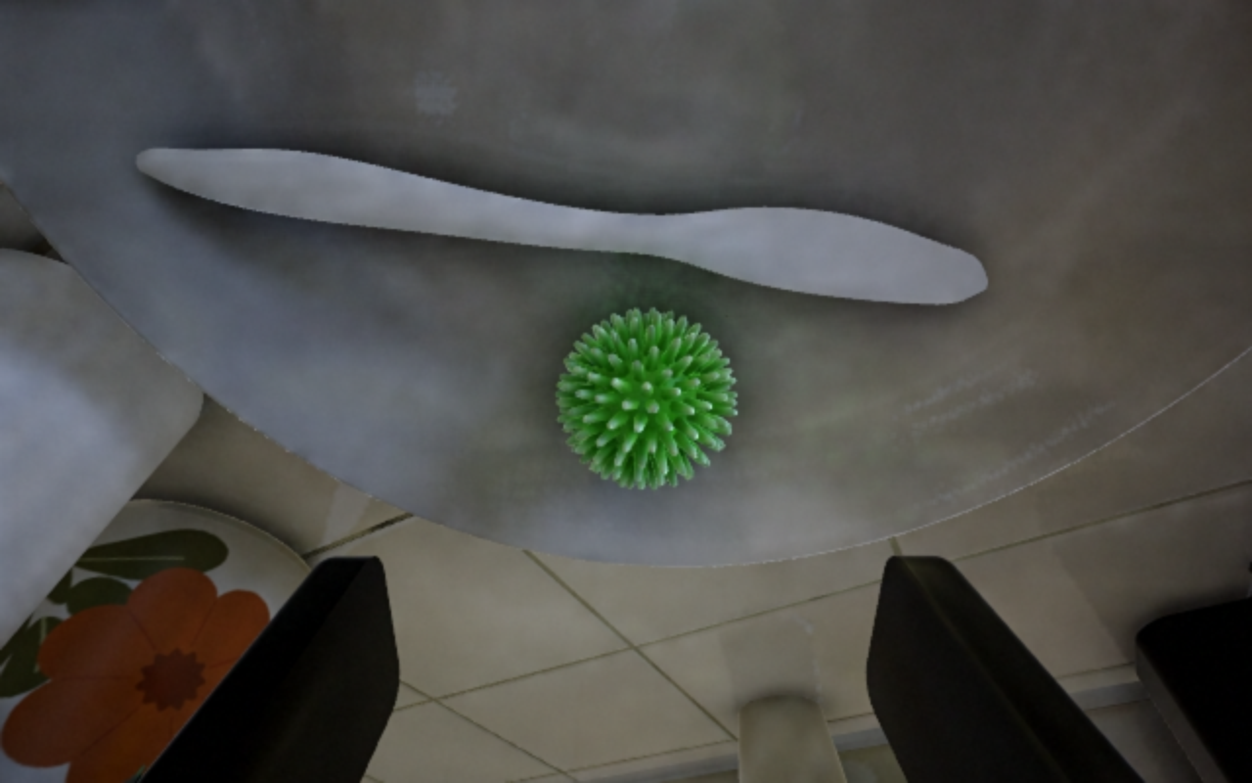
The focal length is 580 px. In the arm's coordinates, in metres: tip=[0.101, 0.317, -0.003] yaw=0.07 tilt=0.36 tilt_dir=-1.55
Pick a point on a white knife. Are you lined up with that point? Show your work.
White knife: at (403, 198)
Going straight down, the gripper lands at: (632, 408)
Error right in the image ~ -0.040 m
Error up in the image ~ 0.032 m
Image right, in the arm's axes = (cos(yaw), sin(yaw)) = (cos(0.07), sin(0.07)) = (0.998, 0.070)
Image up, in the arm's axes = (-sin(yaw), cos(yaw)) = (-0.070, 0.998)
Move = error right * image right + error up * image up = -0.040 * (0.998, 0.070) + 0.032 * (-0.070, 0.998) = (-0.042, 0.029) m
Target = tip + move = (0.101, 0.317) + (-0.042, 0.029) = (0.059, 0.346) m
Distance to move = sqrt((-0.042)**2 + 0.029**2) = 0.051 m
Lined up (within 0.02 m)? 0.051 >= 0.02, so no
